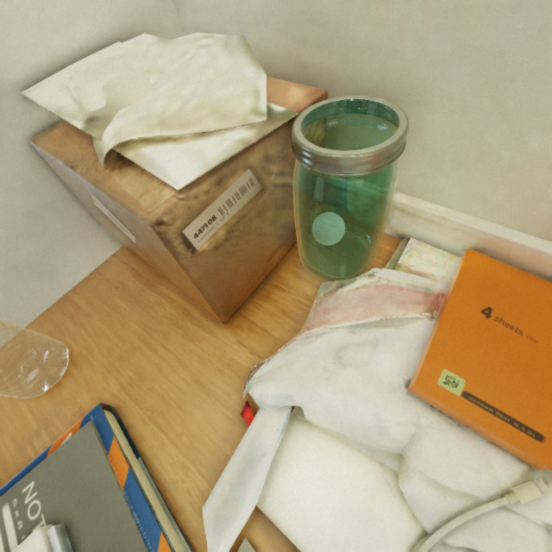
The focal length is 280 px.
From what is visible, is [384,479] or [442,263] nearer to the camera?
[384,479]

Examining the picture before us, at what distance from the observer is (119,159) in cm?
23.2

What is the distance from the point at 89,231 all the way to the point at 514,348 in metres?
0.480

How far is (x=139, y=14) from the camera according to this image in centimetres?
30.6

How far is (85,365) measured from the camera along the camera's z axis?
0.313m

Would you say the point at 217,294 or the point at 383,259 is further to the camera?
the point at 383,259

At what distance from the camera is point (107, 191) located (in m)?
0.208

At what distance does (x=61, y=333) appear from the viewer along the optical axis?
341 mm

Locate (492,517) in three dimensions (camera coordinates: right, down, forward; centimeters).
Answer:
(14.4, 16.1, 18.5)

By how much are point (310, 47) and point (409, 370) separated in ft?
1.043

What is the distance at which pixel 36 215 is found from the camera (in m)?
0.311

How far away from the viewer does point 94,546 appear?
195 millimetres

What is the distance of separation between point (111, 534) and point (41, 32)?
16.63 inches

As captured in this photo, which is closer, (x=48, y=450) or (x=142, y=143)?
(x=142, y=143)

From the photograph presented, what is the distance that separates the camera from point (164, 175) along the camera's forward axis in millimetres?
195

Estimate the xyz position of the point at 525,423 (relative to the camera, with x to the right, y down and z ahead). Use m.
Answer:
(0.182, 0.107, 0.202)

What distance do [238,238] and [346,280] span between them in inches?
4.85
